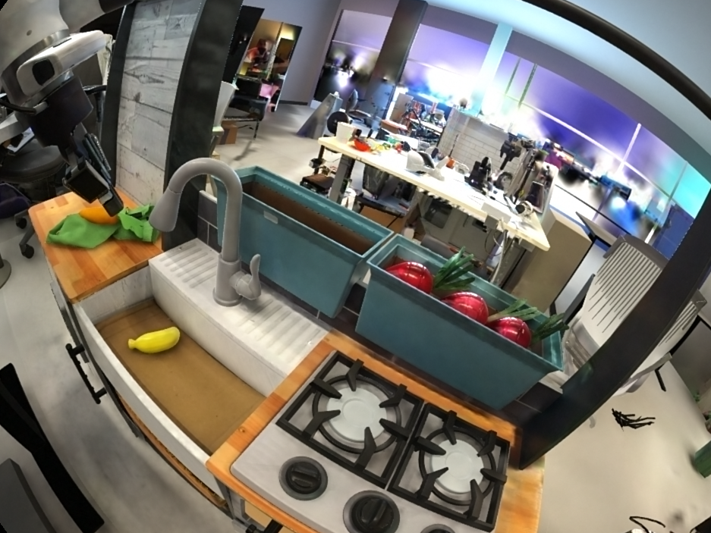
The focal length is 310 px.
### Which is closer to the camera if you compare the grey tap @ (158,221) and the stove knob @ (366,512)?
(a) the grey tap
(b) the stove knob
b

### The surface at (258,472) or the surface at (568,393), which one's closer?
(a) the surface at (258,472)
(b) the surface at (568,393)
a

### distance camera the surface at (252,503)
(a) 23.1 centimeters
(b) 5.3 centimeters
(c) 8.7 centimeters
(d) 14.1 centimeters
a

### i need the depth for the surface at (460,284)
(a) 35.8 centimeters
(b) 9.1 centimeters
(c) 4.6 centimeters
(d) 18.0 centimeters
a

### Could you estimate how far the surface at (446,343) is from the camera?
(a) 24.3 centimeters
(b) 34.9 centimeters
b

